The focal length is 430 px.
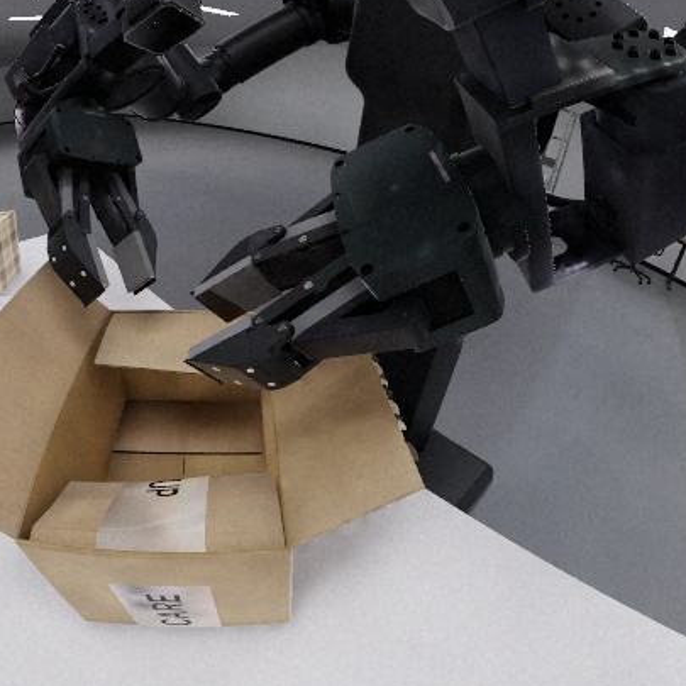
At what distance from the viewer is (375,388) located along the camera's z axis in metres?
0.226

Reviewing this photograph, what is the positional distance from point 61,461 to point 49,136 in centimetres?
20.5

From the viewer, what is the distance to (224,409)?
15.30 inches

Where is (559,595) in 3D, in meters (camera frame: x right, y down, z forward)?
(0.168, 0.200, 0.263)

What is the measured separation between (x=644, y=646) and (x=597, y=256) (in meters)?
0.310

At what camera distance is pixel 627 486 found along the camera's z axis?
1.480 metres

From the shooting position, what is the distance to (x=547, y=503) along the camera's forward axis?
136.9cm

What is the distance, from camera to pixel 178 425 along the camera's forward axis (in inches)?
14.14

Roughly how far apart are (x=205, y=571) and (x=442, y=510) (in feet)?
0.718

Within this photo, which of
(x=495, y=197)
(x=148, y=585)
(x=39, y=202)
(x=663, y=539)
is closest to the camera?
(x=495, y=197)

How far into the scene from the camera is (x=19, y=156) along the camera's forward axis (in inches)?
8.77

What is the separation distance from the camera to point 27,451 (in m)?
0.184

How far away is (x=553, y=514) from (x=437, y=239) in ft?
5.078

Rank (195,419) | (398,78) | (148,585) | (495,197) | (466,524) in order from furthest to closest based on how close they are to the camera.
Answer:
(398,78) → (195,419) → (466,524) → (148,585) → (495,197)

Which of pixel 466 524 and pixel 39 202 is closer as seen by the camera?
pixel 39 202

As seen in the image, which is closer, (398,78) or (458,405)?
(398,78)

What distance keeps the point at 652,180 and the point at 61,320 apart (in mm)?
357

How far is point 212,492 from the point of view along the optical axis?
213mm

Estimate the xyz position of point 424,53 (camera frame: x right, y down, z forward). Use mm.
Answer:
(100, -388, 470)

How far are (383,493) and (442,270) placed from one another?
0.100 metres

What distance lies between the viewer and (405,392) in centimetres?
96.2

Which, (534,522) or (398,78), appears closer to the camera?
(398,78)

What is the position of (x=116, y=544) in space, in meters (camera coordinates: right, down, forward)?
(-0.107, 0.091, 0.162)
